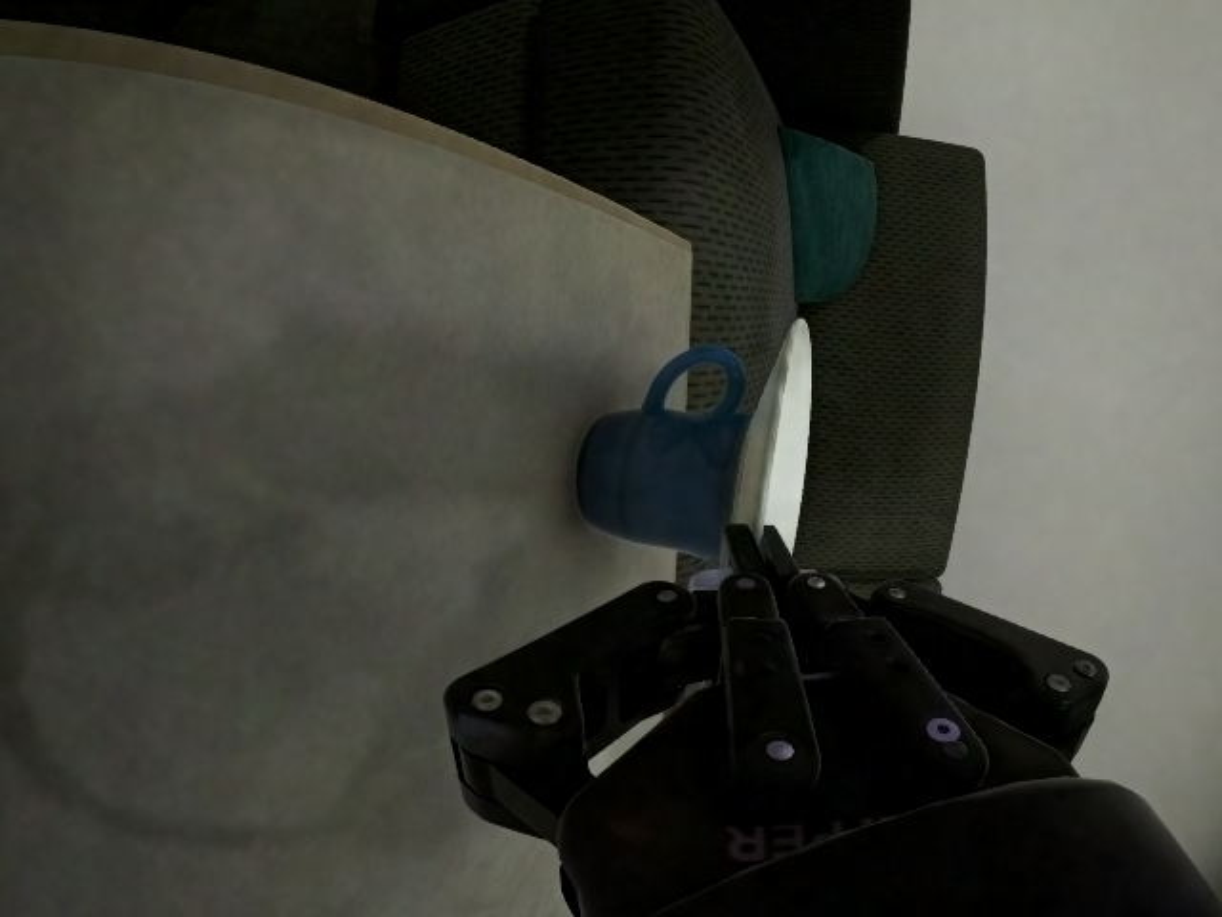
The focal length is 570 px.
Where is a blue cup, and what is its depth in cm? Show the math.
Location: (650, 499)
Opposite edges: (641, 546), (684, 351)
Span in pixels = sqrt((684 - 641)**2 + (546 - 351)**2) = 200 px
Actual span ~ 8.0 cm
Distance from the camera = focal length * actual span / span in pixels = 570 * 8.0 / 200 = 22.8 cm
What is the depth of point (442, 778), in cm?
16.9
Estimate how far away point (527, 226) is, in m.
0.180
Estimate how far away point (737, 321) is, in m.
0.481
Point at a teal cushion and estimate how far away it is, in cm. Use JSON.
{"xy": [827, 243], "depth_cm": 69.3}
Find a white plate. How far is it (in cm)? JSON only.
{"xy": [766, 438], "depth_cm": 15.7}
